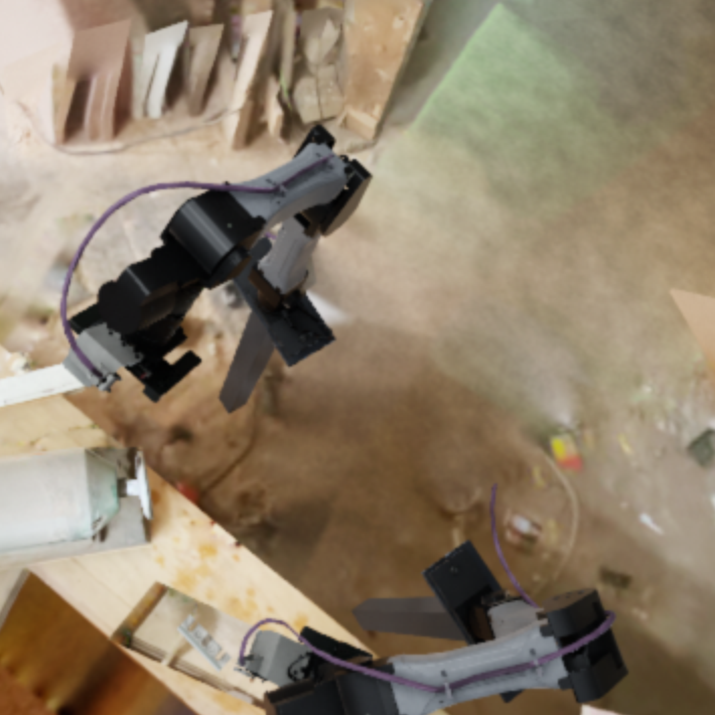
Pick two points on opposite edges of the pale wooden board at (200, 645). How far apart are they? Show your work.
Real span ≈ 9.8 cm
Edges: (187, 675), (217, 610)
Span in pixels = √((217 − 187)² + (675 − 610)²) = 72 px
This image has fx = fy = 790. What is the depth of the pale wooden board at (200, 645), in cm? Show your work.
Distance = focal length × real span ÷ span in pixels = 790 × 9.8 ÷ 72 = 107.5 cm
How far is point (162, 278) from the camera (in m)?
0.788
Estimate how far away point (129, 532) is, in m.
1.186
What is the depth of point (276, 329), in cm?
135.3
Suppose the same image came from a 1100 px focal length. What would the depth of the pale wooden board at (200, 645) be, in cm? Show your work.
Distance = focal length × real span ÷ span in pixels = 1100 × 9.8 ÷ 72 = 149.7 cm
